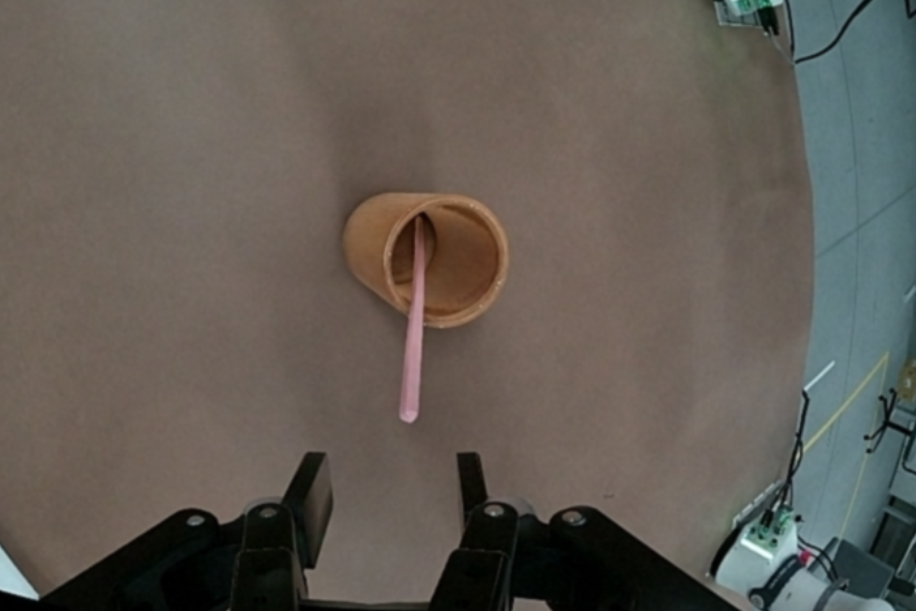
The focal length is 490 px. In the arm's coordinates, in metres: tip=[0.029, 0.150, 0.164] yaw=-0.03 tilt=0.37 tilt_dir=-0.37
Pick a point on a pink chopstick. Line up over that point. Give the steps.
Pink chopstick: pixel (406, 414)
Going straight down, the gripper lands at: (305, 307)
Offset right in the picture ≈ 0.021 m
Offset up in the picture ≈ -0.004 m
Picture right, in the arm's axes = (cos(yaw), sin(yaw)) = (cos(-0.03), sin(-0.03)) = (1.000, -0.030)
Picture up, in the arm's axes = (-sin(yaw), cos(yaw)) = (0.030, 1.000)
Move = offset right × picture right + offset up × picture up = 0.021 × (1.000, -0.030) + (-0.004) × (0.030, 1.000) = (0.021, -0.005) m
Target = tip + move = (0.029, 0.150) + (0.021, -0.005) = (0.050, 0.145) m
Length of the move = √(0.021² + (-0.005)²) = 0.022 m
Lined up before the move (within 0.02 m)? 0.022 ≥ 0.02, so no
